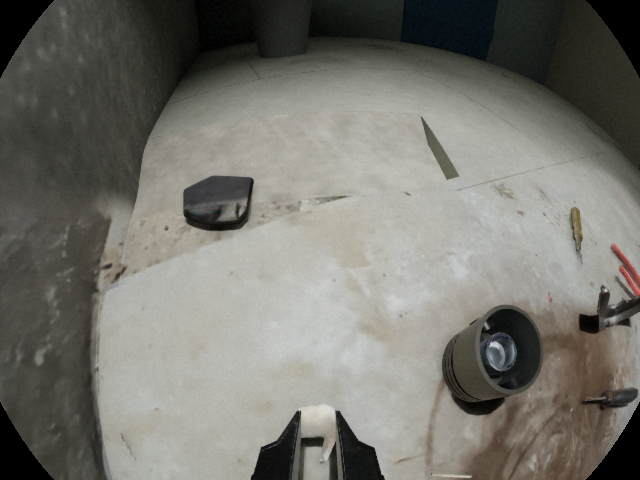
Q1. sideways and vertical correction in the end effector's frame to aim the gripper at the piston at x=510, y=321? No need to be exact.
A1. To center the piston at x=510, y=321 on the tool axis, the gripper moves 14 cm to the right and 2 cm up.

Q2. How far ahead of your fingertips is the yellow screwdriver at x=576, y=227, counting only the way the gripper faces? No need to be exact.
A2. The remaining forward travel before the fingers are even with the yellow screwdriver at x=576, y=227 is 13 cm.

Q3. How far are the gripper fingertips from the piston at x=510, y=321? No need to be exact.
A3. The distance from the fingertips to the piston at x=510, y=321 is 15 cm.

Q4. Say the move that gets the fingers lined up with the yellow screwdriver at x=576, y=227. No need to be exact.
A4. For a straight-on approach to the yellow screwdriver at x=576, y=227, shift the end effector 38 cm to the right and 10 cm up.

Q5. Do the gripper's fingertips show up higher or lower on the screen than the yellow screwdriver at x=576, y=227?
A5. In the image, the gripper's fingertips appear lower than the yellow screwdriver at x=576, y=227.

